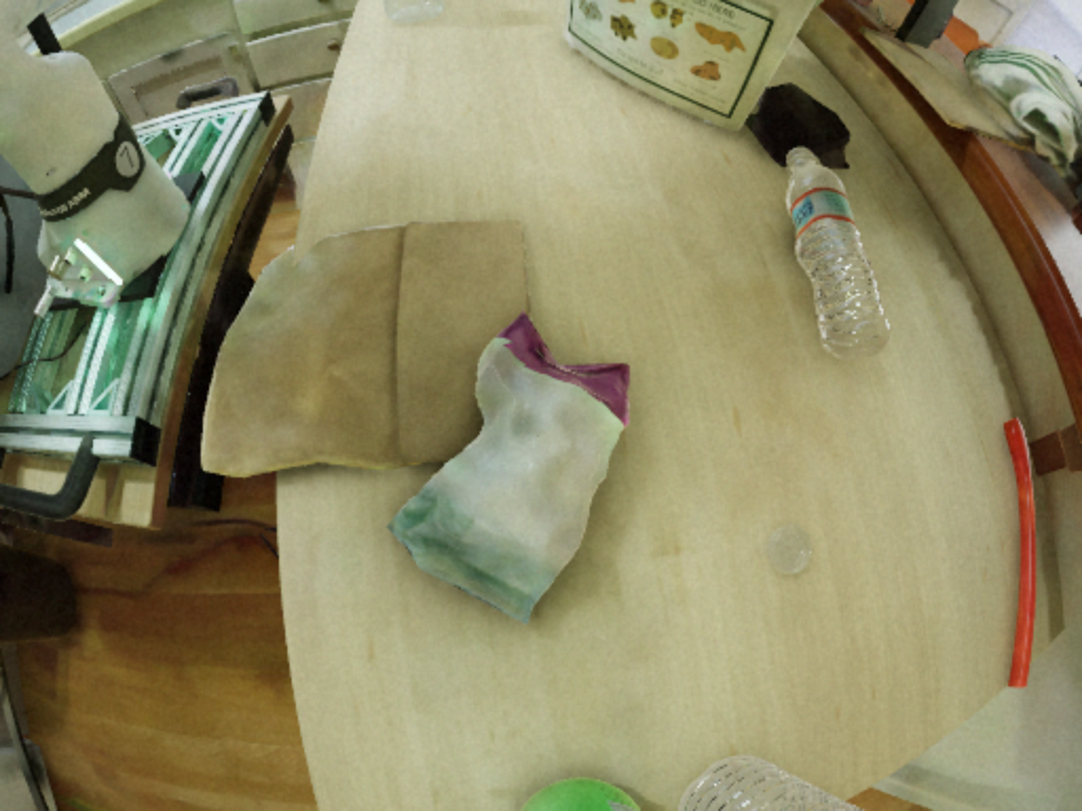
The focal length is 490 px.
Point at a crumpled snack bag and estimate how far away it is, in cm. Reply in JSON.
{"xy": [569, 434], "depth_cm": 20.9}
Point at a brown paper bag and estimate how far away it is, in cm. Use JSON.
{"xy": [396, 364], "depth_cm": 27.8}
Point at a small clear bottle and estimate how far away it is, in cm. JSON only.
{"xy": [829, 229], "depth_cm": 29.3}
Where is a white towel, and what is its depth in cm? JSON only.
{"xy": [1004, 108], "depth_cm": 24.7}
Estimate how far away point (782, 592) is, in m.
0.250
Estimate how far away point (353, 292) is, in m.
0.285
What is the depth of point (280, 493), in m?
0.246
